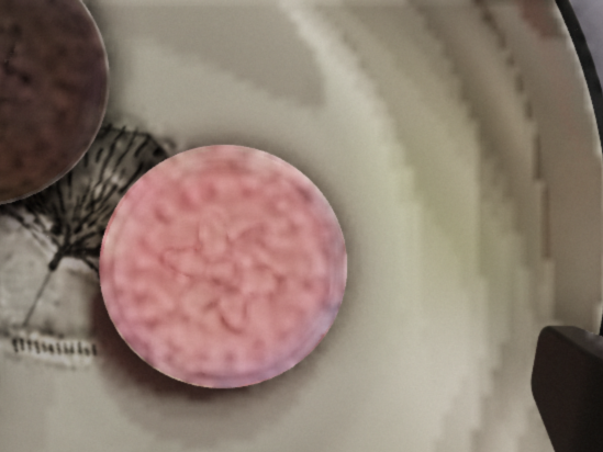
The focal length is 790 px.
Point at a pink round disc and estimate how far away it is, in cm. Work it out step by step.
Position in the image: (233, 259)
Opposite edges: (136, 353), (310, 179)
Span in the image = sqrt((310 - 136)^2 + (353 - 179)^2) = 246 px
Real span: about 4.5 cm
Distance from the camera = focal length * real span / span in the image = 790 * 4.5 / 246 = 14.5 cm
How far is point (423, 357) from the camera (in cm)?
14.8
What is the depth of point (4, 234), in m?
0.150
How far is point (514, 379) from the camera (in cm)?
13.9
